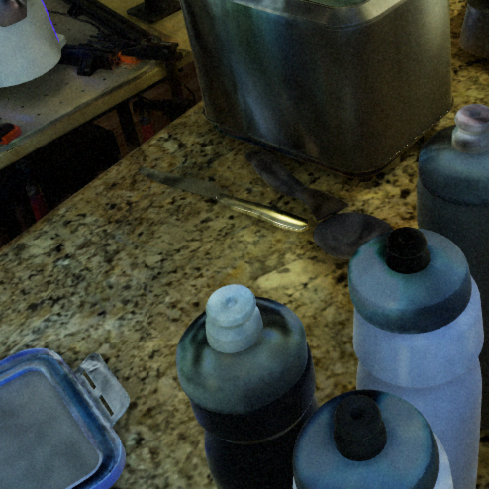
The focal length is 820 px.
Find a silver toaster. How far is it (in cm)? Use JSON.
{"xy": [293, 11], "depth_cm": 76.0}
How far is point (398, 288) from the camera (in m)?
0.43
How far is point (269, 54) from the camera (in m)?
0.81
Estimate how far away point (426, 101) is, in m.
0.86
